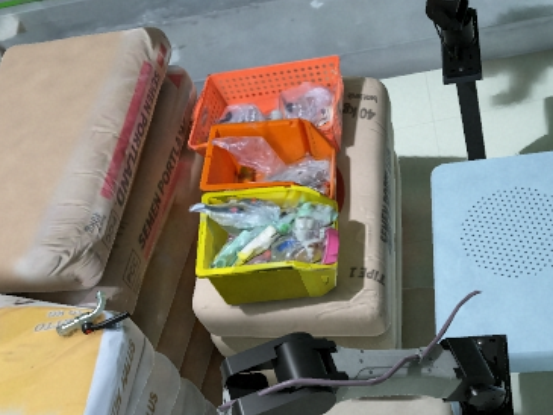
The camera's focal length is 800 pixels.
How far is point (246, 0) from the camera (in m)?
2.597
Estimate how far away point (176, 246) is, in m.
1.546
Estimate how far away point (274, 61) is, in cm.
240.6
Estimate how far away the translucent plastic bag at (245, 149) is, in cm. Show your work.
Real span ≈ 15.0 cm
Endpoints: (212, 138), (284, 162)
Apparent span = √((284 − 212)² + (162 − 138)²) = 76 px
Depth = focal length × real span / apparent span = 800 × 15.0 / 76 = 157.9 cm
